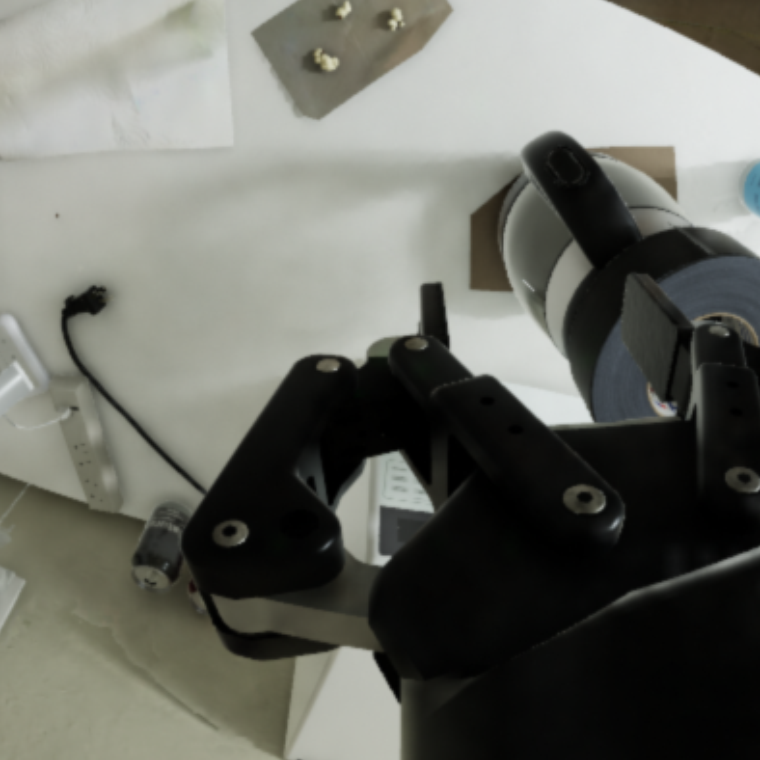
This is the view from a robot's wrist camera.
Before approaching the point at [556, 309], the arm must first move 6.7 centimeters to the right and 10.0 centimeters down.
The forward distance from the fingertips along the tool axis to the point at [471, 257] is 39.1 centimeters.
